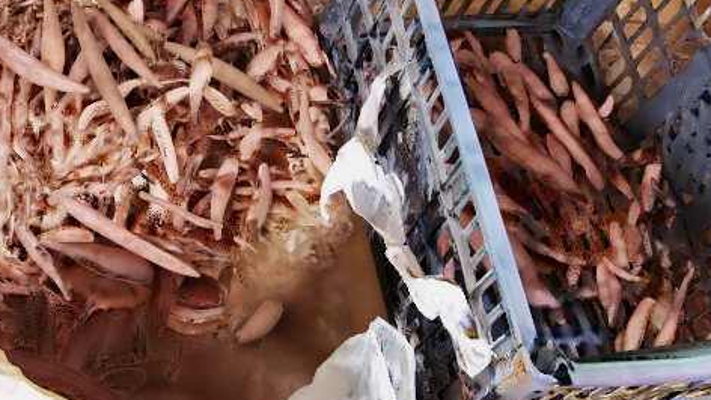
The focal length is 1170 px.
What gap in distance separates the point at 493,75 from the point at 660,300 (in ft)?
1.007

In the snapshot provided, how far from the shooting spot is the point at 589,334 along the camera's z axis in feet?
4.079

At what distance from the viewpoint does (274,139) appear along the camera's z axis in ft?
4.050

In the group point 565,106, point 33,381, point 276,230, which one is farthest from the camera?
point 565,106

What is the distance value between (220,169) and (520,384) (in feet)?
1.264

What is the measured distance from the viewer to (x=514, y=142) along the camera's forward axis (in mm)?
1231

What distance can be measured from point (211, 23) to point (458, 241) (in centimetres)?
39.0

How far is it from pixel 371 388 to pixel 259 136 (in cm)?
35.1

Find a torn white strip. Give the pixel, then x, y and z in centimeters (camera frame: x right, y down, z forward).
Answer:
(386, 203), at (2.5, 0.3, 102.2)

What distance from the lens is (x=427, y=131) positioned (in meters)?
1.061

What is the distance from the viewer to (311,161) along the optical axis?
4.085 ft

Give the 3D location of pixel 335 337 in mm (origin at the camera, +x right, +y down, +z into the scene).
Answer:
(-21, 137, 1178)

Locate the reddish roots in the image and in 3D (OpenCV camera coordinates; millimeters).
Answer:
(589, 152), at (242, -50, 1275)

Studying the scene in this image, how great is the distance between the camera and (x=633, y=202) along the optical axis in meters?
1.269

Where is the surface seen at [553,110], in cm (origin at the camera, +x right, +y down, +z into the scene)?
(21.3, -9.7, 132.1)

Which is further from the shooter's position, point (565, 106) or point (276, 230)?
point (565, 106)

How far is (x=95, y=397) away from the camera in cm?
103.7

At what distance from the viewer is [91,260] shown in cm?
105.4

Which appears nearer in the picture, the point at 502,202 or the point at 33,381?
the point at 33,381
